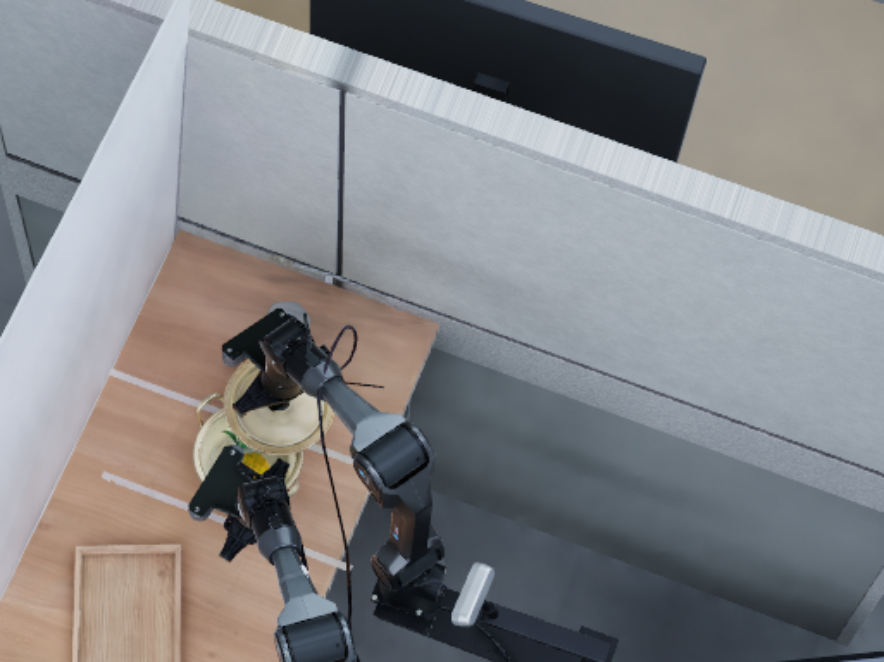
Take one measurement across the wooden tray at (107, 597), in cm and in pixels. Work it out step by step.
Actual span ≈ 15.8 cm
Edge pixels: (74, 630), (180, 630)
Apparent span = 180 − 74 = 106 px
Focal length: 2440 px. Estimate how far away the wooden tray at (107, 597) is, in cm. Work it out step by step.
Distance = focal length × actual span / apparent span = 2440 × 15.8 / 106 = 363.7 cm
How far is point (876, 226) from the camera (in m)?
3.940
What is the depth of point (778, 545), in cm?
413.6
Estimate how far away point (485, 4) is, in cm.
353.5
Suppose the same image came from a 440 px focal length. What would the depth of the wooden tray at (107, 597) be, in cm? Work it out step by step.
Distance = focal length × actual span / apparent span = 440 × 15.8 / 106 = 65.6 cm
